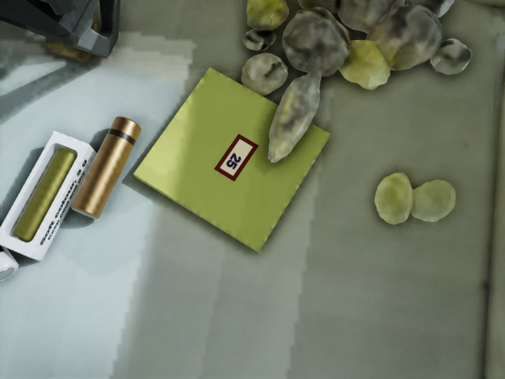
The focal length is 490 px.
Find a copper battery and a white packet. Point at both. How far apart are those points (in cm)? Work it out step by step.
Copper battery: pixel (126, 138), depth ≈ 24.7 cm
White packet: pixel (67, 153), depth ≈ 24.5 cm
Difference across the image ≈ 3.0 cm
Depth difference = 24.7 - 24.5 = 0.2 cm
Total distance = √(difference across the image² + depth difference²) = √(3.0² + 0.2²) = 3.0 cm
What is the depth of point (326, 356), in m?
0.23
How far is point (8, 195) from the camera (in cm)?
25.3
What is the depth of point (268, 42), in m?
0.27
